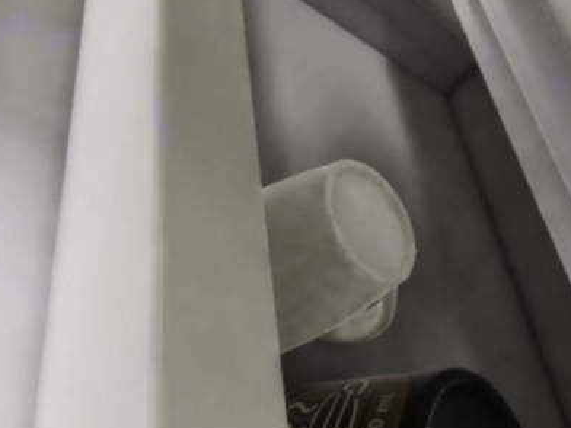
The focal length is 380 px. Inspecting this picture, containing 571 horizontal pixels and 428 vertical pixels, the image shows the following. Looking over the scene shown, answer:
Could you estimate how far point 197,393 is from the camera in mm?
44

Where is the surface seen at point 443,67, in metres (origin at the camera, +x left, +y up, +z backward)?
(-0.217, 0.201, -0.507)

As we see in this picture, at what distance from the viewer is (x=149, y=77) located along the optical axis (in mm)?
63

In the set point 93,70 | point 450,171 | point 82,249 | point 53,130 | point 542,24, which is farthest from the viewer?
point 450,171

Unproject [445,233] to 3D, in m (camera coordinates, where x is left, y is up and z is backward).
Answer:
(-0.163, -0.020, -0.376)

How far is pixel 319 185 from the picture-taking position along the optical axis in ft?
0.388

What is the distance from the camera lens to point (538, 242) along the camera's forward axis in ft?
1.369

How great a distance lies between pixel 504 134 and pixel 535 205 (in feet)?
0.334

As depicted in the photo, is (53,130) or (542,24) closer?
(53,130)

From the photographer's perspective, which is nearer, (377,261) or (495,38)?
(377,261)

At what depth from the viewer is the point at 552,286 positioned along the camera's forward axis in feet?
1.309

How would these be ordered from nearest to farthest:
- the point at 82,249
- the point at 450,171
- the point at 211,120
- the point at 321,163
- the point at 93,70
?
the point at 211,120 → the point at 82,249 → the point at 93,70 → the point at 321,163 → the point at 450,171

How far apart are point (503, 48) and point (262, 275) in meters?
0.226

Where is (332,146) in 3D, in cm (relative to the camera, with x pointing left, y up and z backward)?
(-4.0, 5.7, -31.5)

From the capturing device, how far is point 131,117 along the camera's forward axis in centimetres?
6.9

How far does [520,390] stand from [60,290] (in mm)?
401

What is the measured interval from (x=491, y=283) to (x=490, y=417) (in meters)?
0.281

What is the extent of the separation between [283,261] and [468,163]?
0.457m

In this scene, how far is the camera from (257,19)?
321 mm

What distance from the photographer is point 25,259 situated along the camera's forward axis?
0.373ft

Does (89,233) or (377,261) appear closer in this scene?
(89,233)

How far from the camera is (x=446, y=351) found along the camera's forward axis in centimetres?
29.7

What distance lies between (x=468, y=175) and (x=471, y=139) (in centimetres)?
6.0
